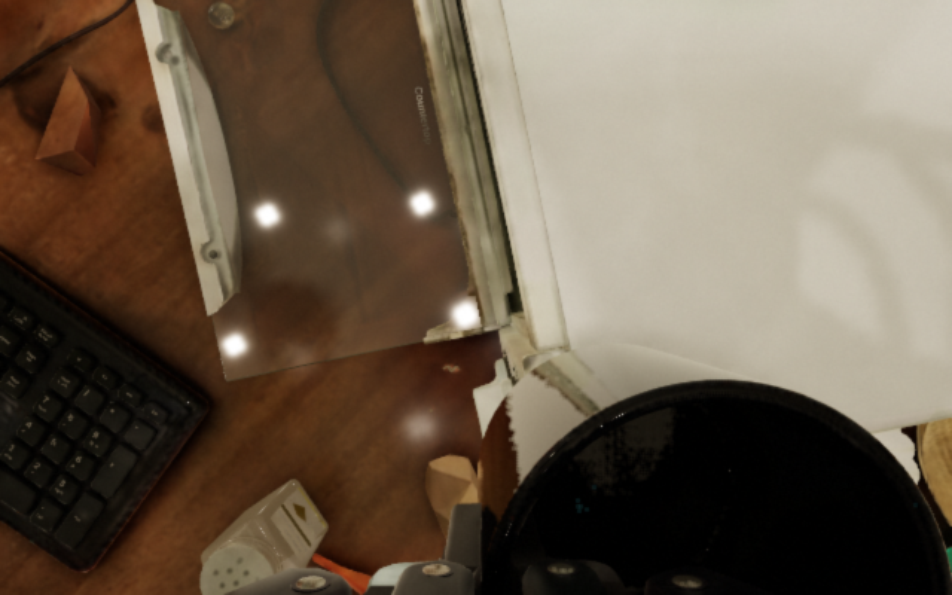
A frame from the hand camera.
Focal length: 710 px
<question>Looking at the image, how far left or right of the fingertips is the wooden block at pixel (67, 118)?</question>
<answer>left by 25.8cm</answer>
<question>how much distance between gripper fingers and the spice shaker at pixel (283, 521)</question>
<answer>28.6cm</answer>
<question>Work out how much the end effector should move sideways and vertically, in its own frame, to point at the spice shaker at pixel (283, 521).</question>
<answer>left by 11.4cm / down by 7.6cm</answer>
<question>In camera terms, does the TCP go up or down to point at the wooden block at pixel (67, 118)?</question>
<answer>up</answer>
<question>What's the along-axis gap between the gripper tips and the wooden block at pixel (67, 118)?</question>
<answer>28.9cm</answer>
